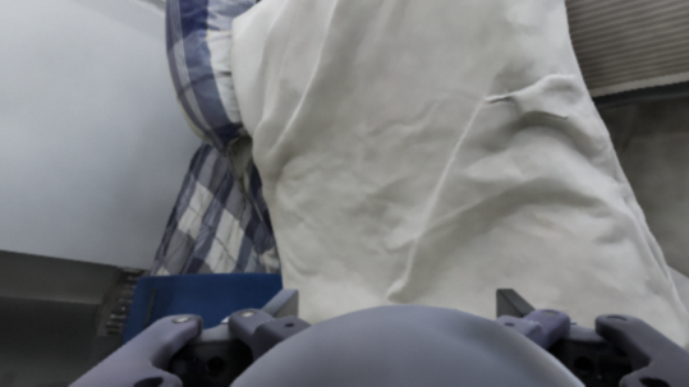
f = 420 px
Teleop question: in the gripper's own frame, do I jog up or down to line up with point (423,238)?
Up.

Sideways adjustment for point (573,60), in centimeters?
Right by 12.9 centimeters.

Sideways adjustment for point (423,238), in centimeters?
Right by 2.5 centimeters.

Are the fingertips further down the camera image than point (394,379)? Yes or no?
No.

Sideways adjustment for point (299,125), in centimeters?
Left by 10.5 centimeters.

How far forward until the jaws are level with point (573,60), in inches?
3.9 inches.

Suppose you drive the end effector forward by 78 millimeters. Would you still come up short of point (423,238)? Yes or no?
Yes.

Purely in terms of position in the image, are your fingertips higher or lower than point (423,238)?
Lower.

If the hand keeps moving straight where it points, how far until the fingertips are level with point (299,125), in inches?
10.8 inches.

